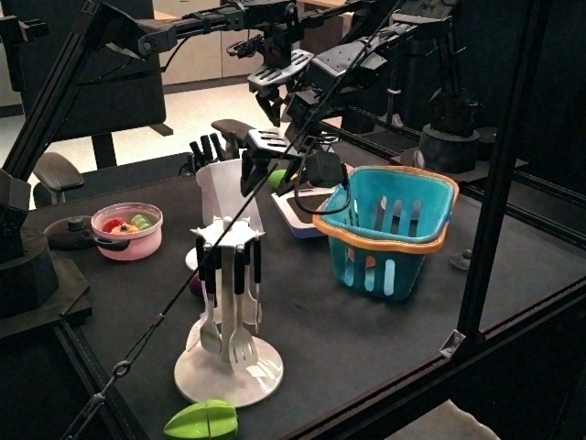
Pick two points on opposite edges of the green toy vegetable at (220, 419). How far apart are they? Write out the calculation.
True size ~ 3.4 cm
Edge pixels: (208, 419), (238, 419)
Size in pixels = 238 - 208 = 30 px
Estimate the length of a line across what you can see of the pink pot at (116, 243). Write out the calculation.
True size ~ 10.7 cm
Edge pixels: (94, 231), (160, 231)
Size in pixels = 160 - 94 = 66 px
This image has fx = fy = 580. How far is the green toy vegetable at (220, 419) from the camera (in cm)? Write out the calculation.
Depth = focal length * true size / size in pixels = 580 * 3.4 / 30 = 65.7 cm
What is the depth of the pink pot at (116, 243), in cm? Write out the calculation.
Depth = focal length * true size / size in pixels = 580 * 10.7 / 66 = 94.0 cm
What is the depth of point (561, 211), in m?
1.193
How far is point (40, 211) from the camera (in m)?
1.114
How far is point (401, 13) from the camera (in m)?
1.016
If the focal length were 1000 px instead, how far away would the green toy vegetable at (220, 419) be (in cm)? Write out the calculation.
Depth = focal length * true size / size in pixels = 1000 * 3.4 / 30 = 113.3 cm
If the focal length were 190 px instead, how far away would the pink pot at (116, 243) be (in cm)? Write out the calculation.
Depth = focal length * true size / size in pixels = 190 * 10.7 / 66 = 30.8 cm
